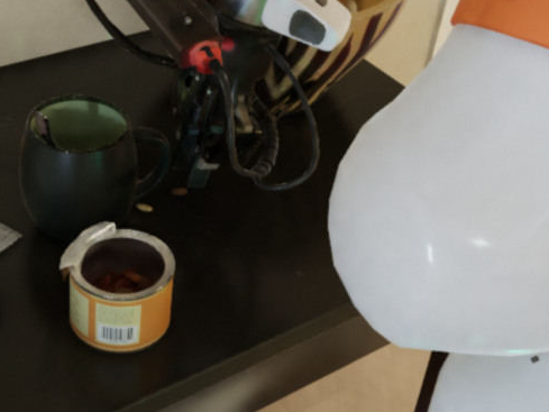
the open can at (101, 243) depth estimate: 88.3 centimetres.
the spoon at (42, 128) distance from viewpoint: 85.4 centimetres.
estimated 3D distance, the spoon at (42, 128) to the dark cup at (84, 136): 12.7 centimetres.
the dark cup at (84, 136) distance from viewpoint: 98.1 centimetres.
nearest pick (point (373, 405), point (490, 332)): Point (490, 332).
